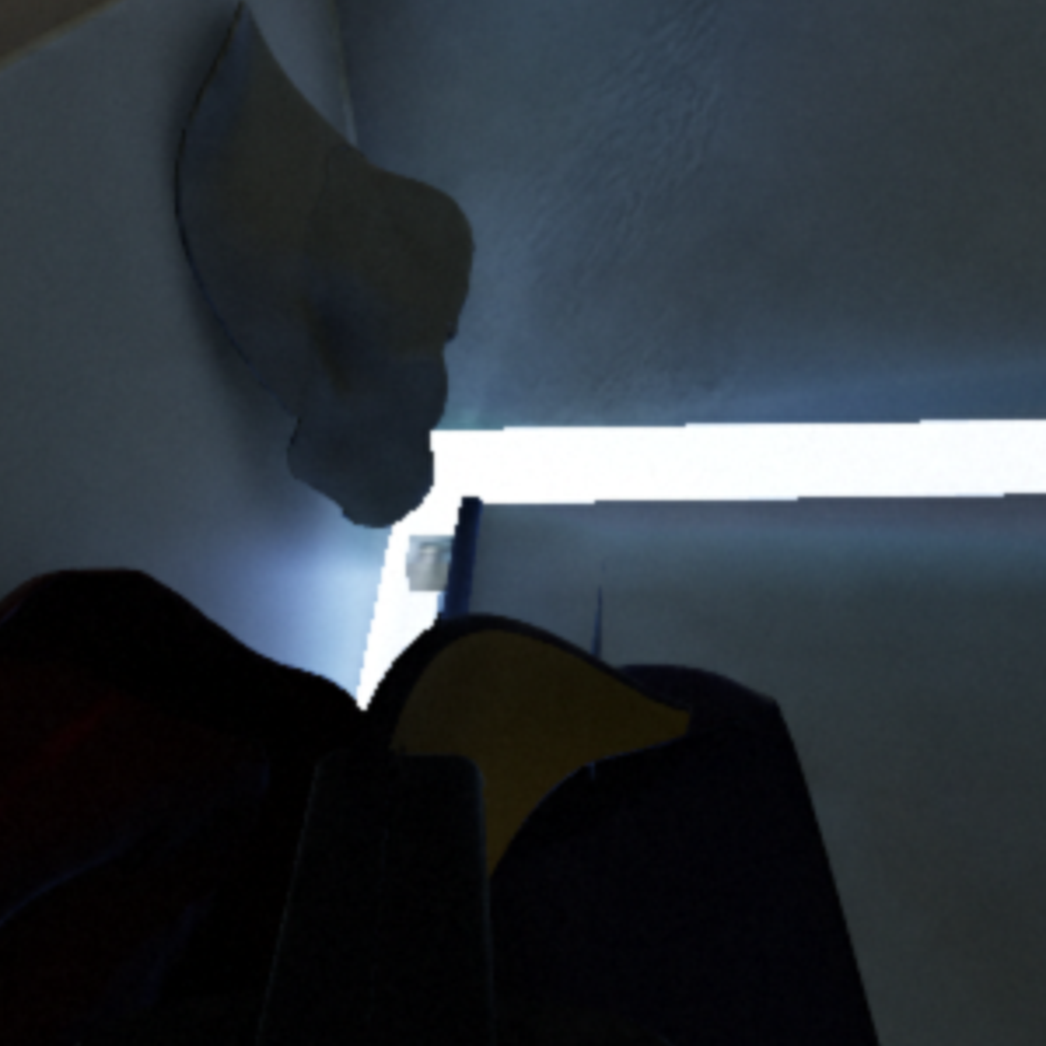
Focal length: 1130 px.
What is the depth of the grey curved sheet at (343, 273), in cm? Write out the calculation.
Physical size ~ 19.0 cm
Endpoints: (227, 36), (433, 456)
Size in pixels = sqrt((433 - 227)**2 + (456 - 36)**2) = 468 px
Distance = focal length * physical size / size in pixels = 1130 * 19.0 / 468 = 45.9 cm
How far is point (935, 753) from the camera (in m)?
0.576
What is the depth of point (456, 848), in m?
0.079
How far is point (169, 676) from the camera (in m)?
0.301
